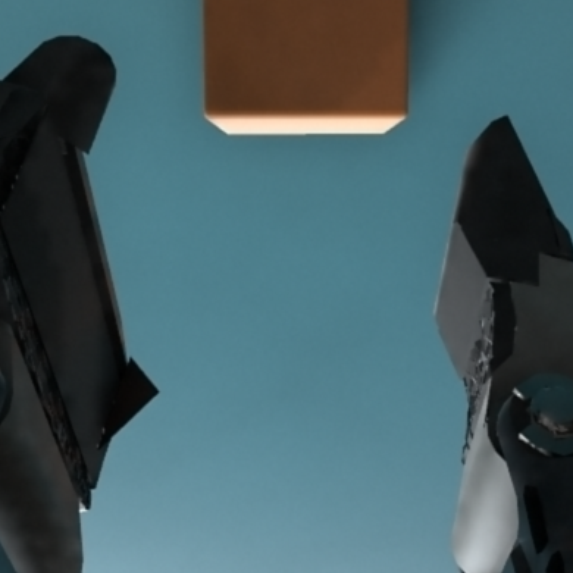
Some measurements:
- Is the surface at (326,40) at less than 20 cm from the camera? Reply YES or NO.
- YES.
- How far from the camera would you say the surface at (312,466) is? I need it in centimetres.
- 28.6 cm.
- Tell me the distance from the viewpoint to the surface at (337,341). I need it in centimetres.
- 23.2 cm.
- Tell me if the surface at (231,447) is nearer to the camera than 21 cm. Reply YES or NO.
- NO.
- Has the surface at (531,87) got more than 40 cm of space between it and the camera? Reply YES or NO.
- NO.
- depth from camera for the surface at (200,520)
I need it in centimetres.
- 31.7 cm.
